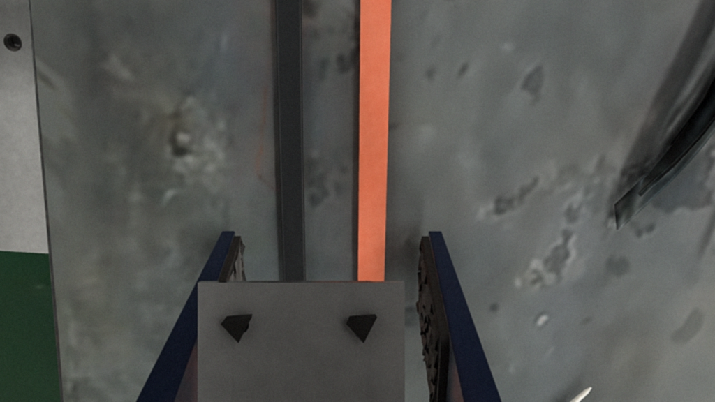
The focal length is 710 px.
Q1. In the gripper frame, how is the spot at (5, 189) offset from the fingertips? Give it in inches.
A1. 10.4 inches left, then 4.4 inches down, then 12.9 inches forward

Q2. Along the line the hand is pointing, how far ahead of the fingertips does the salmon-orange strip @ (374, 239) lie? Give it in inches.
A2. 0.3 inches

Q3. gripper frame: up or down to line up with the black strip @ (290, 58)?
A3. up

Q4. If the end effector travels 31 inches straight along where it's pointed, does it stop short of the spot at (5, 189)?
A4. no

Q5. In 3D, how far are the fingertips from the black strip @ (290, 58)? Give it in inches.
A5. 2.5 inches

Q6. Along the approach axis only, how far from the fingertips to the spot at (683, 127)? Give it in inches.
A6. 0.4 inches

